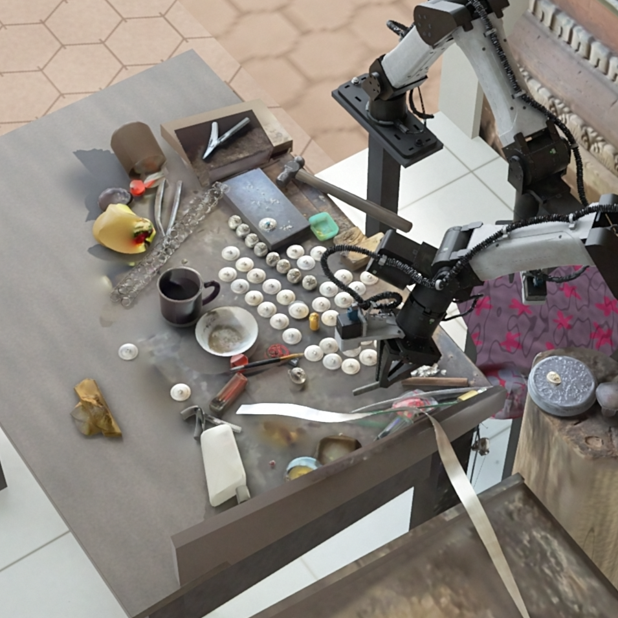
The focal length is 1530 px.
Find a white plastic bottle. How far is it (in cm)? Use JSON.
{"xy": [224, 479], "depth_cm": 211.5}
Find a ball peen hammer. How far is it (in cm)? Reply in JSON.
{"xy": [290, 167], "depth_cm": 249.8}
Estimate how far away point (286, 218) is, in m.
2.432
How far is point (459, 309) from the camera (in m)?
2.784
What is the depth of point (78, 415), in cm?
220.4
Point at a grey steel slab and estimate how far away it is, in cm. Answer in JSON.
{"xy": [259, 193], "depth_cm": 246.6}
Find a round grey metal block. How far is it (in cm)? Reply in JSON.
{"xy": [578, 389], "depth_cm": 242.6}
